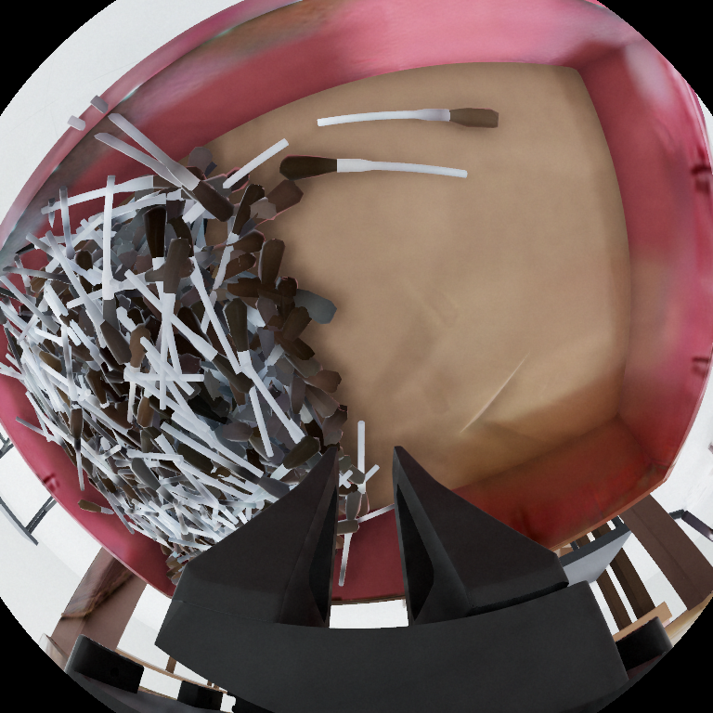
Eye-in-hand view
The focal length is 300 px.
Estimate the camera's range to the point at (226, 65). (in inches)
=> 1.6 in.
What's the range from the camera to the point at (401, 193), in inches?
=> 3.2 in.
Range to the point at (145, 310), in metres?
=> 0.086 m.
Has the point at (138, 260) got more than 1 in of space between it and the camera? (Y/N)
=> Y.
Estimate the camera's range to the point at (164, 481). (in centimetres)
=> 10.8 cm.
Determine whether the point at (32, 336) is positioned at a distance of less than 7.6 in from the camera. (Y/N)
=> Y.
